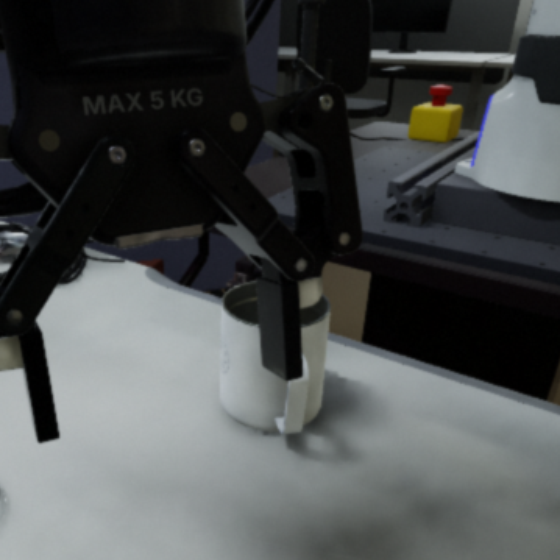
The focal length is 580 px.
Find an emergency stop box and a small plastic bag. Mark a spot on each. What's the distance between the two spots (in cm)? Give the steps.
Emergency stop box: pixel (431, 117), depth ≈ 105.6 cm
Small plastic bag: pixel (13, 241), depth ≈ 78.9 cm
Gap in the image plane ≈ 72.4 cm
Depth gap = 105.6 − 78.9 = 26.7 cm
Distance = √(gap in the image plane² + depth gap²) = √(72.4² + 26.7²) = 77.2 cm
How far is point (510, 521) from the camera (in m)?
0.38
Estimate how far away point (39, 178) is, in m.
0.17
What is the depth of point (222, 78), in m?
0.18
